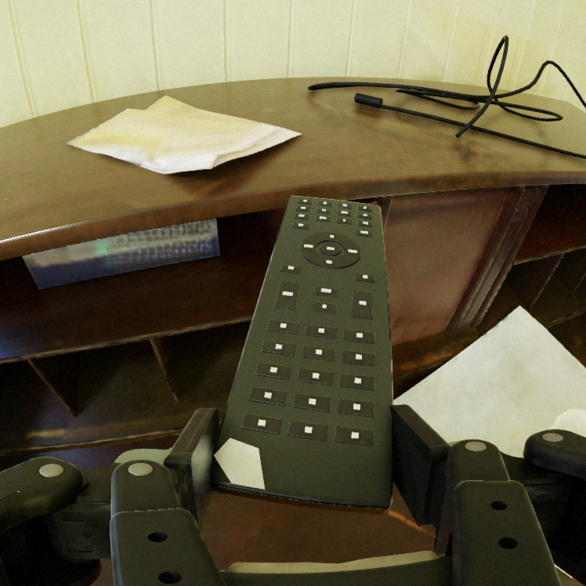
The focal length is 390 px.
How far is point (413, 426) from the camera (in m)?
0.09
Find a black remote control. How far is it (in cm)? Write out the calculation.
Location: (300, 366)
Edges: (244, 345), (392, 361)
Size in the image = √((392 − 244)² + (361 − 345)²) = 149 px
True size ≈ 5.0 cm
Distance from the camera = focal length × true size ÷ size in the image = 390 × 5.0 ÷ 149 = 13.1 cm
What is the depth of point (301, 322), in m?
0.14
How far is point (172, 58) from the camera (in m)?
0.40
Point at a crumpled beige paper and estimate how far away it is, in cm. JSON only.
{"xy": [203, 142], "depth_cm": 26.9}
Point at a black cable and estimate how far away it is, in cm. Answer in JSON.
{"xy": [363, 100], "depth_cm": 34.7}
